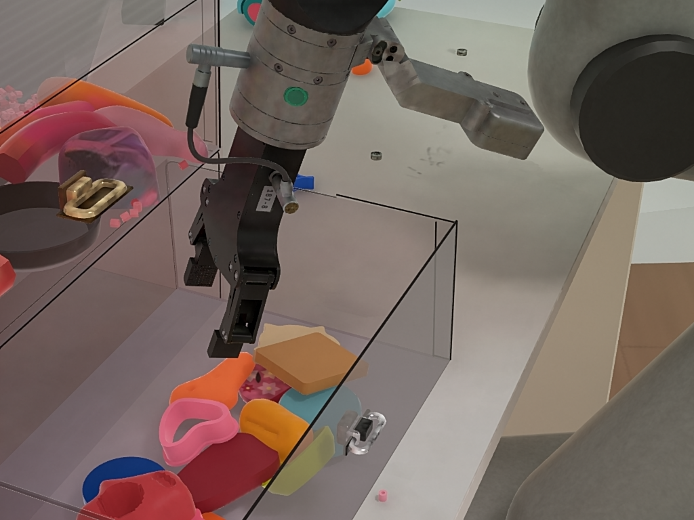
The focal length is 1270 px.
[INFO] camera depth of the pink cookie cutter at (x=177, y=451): 763 millimetres.
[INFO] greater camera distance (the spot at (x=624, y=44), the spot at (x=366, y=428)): The spot at (x=624, y=44).
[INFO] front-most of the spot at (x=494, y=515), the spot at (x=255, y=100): The spot at (x=255, y=100).
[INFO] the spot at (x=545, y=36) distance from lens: 871 millimetres.
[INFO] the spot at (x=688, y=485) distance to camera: 1028 millimetres.
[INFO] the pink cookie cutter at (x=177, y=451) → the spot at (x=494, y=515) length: 579 millimetres.
